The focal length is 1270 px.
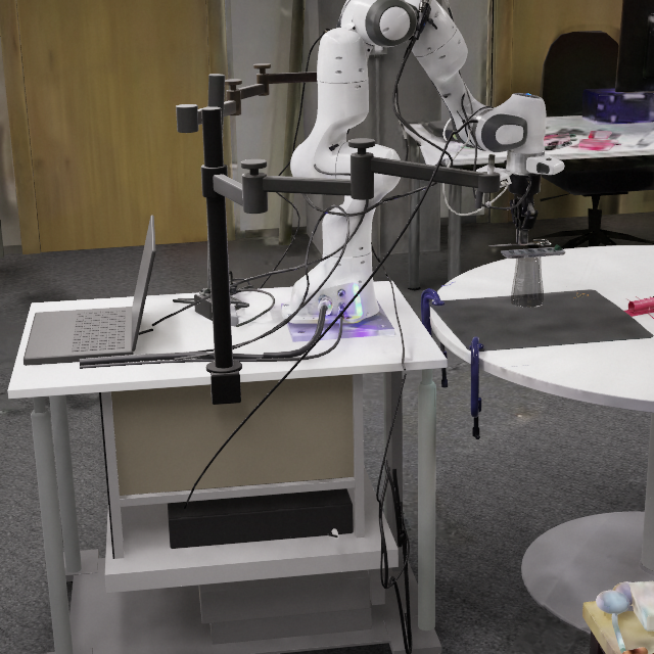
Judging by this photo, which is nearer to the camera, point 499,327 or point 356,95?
point 356,95

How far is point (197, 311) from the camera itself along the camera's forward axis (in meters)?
2.99

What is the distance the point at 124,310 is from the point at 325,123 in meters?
0.66

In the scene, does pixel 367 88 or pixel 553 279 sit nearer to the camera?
pixel 367 88

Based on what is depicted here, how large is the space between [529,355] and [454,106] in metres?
0.62

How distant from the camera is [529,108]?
289.1 cm

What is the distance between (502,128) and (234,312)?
2.415 ft

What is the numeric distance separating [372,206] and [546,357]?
498 millimetres

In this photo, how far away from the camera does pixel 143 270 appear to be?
2.82 meters

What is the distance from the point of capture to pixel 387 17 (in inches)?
103.42

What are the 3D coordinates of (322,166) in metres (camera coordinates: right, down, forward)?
(-0.010, -0.351, 2.775)

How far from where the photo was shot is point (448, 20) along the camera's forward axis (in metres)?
2.75

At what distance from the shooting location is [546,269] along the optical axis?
337.7cm

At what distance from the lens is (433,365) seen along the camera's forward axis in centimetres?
266.0

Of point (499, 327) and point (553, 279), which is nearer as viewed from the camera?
point (499, 327)

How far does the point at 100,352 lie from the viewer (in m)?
2.70

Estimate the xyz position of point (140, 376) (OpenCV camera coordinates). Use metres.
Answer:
(-0.382, 0.101, 2.604)
